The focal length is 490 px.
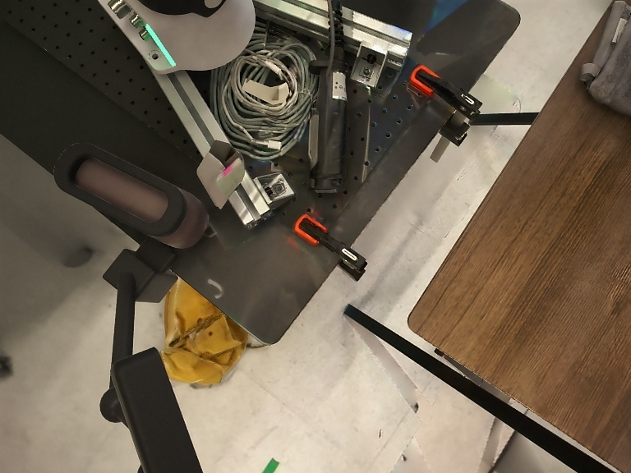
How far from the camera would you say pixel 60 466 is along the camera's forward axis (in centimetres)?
132.4

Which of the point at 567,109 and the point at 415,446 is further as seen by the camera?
the point at 415,446

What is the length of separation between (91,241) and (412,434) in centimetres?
104.9

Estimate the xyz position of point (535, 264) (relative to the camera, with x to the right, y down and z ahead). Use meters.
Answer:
(0.298, 0.037, 0.663)

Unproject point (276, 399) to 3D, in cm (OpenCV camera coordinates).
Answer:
(-10.6, 44.3, 133.0)

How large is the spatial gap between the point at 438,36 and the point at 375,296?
0.796 meters

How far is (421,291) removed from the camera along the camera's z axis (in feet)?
4.462

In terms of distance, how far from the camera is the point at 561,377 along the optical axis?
64.0cm

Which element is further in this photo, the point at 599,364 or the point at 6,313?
the point at 6,313

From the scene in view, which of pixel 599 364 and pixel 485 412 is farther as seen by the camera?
pixel 485 412

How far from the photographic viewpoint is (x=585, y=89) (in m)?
0.697

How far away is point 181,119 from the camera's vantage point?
65.5 cm

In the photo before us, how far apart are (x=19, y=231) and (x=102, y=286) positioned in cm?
30.2

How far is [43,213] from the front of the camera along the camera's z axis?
1.436 m

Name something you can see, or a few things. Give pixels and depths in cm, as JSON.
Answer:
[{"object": "black cylinder", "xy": [329, 133], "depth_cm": 63.5}]

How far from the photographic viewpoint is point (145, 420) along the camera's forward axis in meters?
0.344

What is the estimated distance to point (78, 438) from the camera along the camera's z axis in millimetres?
1334

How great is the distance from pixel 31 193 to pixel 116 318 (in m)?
1.077
